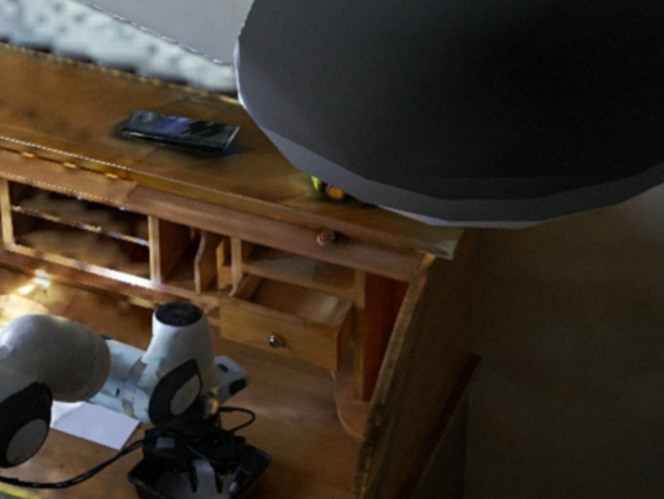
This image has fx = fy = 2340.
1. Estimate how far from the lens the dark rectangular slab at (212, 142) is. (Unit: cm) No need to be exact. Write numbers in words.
three hundred sixty-six centimetres
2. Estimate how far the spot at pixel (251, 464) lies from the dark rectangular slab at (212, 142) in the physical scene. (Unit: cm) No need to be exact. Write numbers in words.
fifty-two centimetres
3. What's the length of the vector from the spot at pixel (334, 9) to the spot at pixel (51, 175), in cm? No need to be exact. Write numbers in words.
two hundred twelve centimetres
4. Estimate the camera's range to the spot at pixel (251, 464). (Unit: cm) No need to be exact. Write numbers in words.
three hundred seventy-two centimetres
